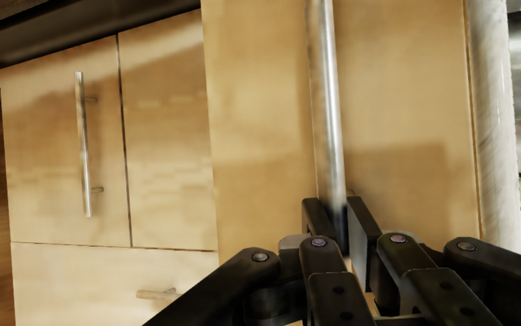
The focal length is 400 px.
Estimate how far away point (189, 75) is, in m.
0.495
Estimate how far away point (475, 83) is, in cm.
32.7
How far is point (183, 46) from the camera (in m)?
0.498
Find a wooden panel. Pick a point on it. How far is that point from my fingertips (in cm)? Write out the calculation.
Where the fingertips would meet: at (331, 218), depth: about 16.7 cm
Wooden panel: at (55, 101), depth: about 61.5 cm
Forward = object depth - fingertip depth = 61.5 - 16.7 = 44.8 cm
Right of the fingertips: about -34.7 cm
Down from the fingertips: about -11.8 cm
Distance = sqrt(forward^2 + right^2 + down^2) = sqrt(44.8^2 + (-34.7)^2 + (-11.8)^2) = 57.9 cm
